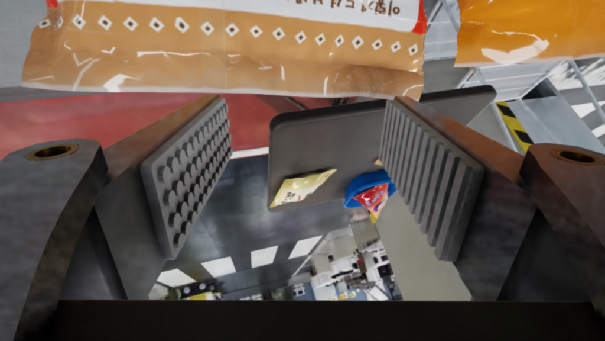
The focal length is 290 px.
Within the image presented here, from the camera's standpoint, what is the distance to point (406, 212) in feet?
5.408

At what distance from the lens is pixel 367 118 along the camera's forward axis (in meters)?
0.868

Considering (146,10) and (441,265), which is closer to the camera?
(146,10)

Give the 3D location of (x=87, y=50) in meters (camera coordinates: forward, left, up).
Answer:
(0.111, 0.083, 0.046)

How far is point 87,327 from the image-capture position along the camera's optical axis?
2.2cm

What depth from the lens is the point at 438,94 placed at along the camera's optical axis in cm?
89.4

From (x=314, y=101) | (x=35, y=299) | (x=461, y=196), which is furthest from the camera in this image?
(x=314, y=101)

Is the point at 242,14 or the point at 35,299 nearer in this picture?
the point at 35,299

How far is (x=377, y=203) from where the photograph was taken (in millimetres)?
1303

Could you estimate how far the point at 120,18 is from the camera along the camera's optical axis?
0.348 feet

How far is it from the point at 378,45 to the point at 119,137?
1.979 metres

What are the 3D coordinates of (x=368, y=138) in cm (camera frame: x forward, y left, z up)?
(98.7, -22.7, 10.8)

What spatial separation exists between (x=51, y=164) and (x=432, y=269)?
1714 millimetres

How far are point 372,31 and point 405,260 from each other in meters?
1.823

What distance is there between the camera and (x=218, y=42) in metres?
0.115

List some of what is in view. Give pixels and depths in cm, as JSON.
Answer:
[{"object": "pale yellow snack bag", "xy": [292, 187], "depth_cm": 109.2}]

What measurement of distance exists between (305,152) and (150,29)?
33.48 inches

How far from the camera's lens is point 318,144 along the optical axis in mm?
934
